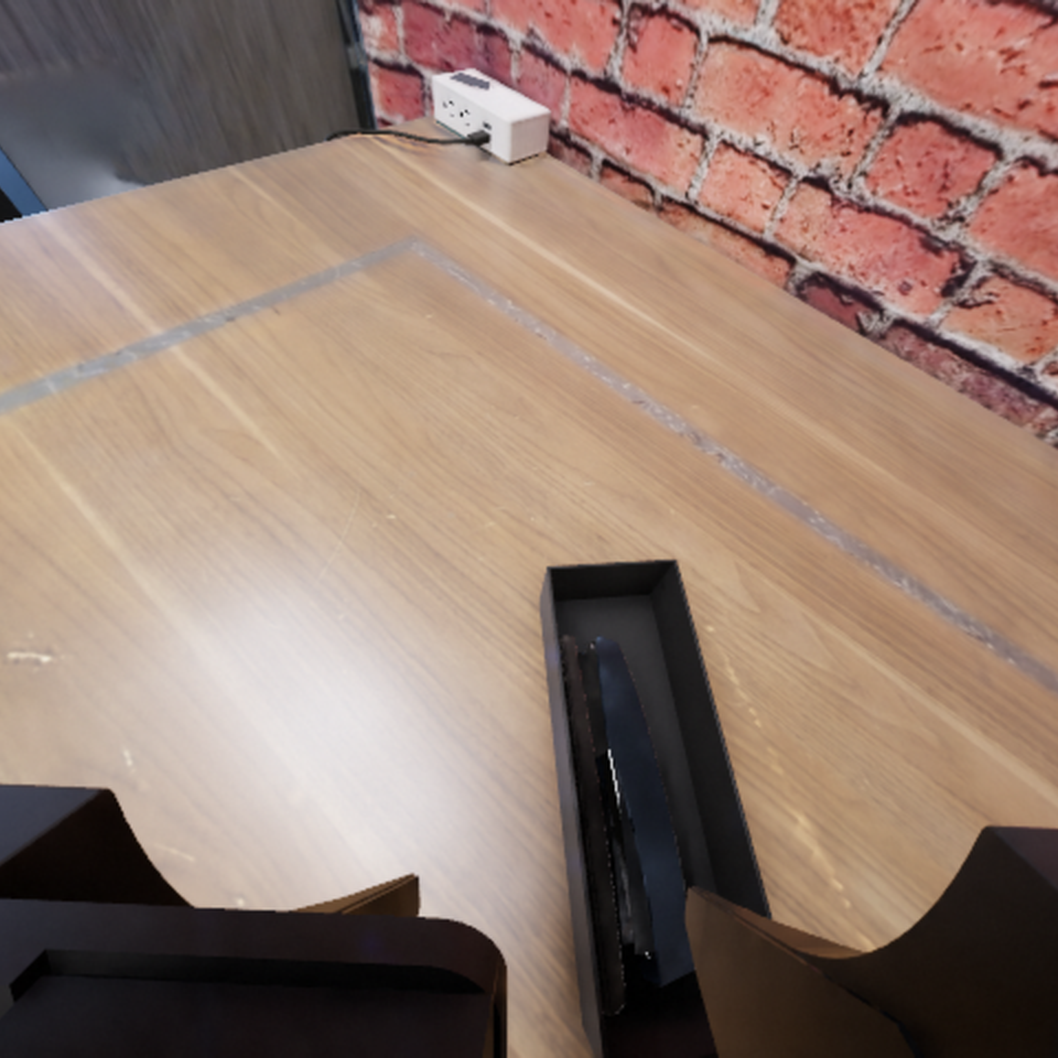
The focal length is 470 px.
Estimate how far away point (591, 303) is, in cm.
47.2
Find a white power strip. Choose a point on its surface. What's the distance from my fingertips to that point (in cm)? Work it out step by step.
Where the fingertips would meet: at (552, 894), depth ≈ 13.1 cm
White power strip: at (527, 137), depth ≈ 58.1 cm
Ahead = object depth − fingertip depth = 58.1 − 13.1 = 45.0 cm
Right of the fingertips ≈ -4.6 cm
Down from the fingertips ≈ -58.8 cm
Distance = √(ahead² + right² + down²) = √(45.0² + (-4.6)² + (-58.8)²) = 74.2 cm
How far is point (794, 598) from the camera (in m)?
0.333
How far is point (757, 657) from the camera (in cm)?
30.7
